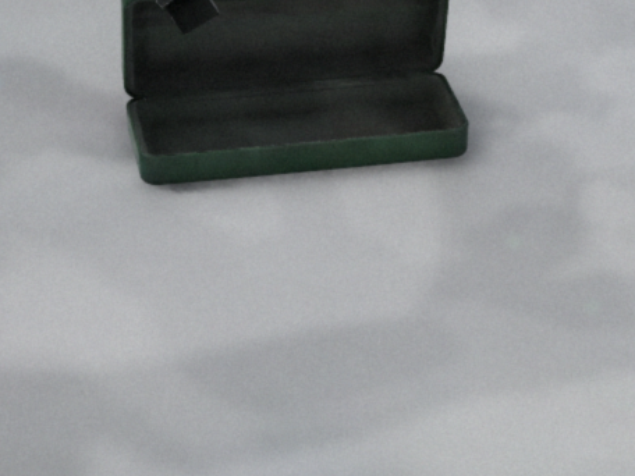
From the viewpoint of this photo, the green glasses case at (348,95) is 1.34 m away.
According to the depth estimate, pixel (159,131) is 1.32 m from the camera.
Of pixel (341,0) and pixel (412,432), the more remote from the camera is pixel (341,0).
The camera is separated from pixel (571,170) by 1.29 m.
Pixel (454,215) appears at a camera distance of 1.25 m.
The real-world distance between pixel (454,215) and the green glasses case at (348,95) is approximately 0.12 m.
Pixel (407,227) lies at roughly 1.24 m from the camera.
